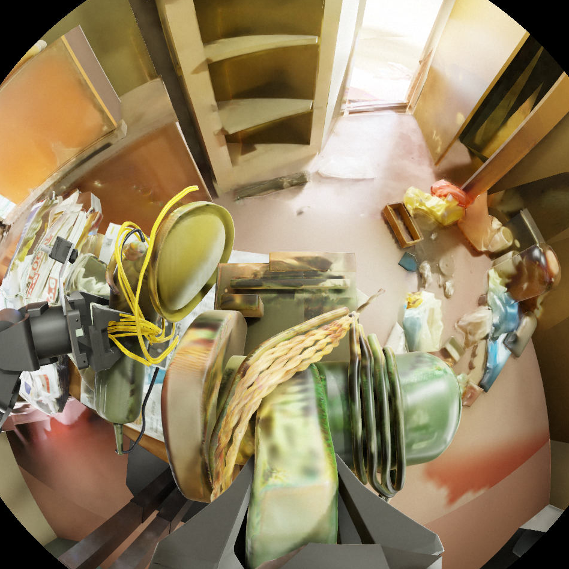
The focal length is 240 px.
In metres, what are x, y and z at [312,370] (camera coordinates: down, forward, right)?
(0.055, 0.150, 0.018)

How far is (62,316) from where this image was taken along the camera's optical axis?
18.3cm

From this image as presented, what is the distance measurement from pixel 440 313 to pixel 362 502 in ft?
4.211

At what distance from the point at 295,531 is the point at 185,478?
0.100m

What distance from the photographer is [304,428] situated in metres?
0.102

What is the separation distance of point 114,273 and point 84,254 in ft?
0.845

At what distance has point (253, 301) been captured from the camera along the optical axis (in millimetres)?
245

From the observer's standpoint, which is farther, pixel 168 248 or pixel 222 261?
pixel 222 261

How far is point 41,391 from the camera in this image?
306mm

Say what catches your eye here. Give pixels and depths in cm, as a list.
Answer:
- yellow plastic bag (443, 213): 122.6 cm
- transparent brown container (508, 275): 96.5 cm
- chest (78, 116): 35.7 cm
- orange-brown cardboard (472, 225): 120.2 cm

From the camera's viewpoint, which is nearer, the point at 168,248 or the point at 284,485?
the point at 284,485

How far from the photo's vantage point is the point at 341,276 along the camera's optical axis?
0.299m

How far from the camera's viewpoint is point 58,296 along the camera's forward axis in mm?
373

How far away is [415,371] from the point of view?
15.5 centimetres

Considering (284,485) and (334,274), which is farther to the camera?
(334,274)

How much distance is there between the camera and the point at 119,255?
0.732 ft

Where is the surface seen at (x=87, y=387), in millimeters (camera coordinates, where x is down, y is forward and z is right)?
(214, 364, -419)

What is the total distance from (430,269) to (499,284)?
487mm
